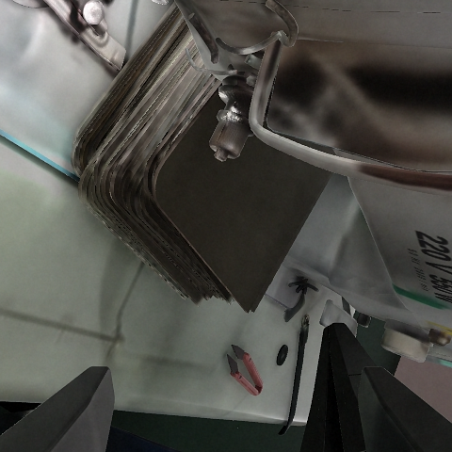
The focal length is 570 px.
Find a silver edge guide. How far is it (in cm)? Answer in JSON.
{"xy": [89, 31], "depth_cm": 28.9}
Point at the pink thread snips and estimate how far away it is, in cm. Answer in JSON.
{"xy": [234, 371], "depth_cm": 53.5}
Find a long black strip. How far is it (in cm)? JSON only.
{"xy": [300, 356], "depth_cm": 67.6}
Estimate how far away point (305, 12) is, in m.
0.162
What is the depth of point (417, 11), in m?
0.144
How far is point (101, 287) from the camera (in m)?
0.356
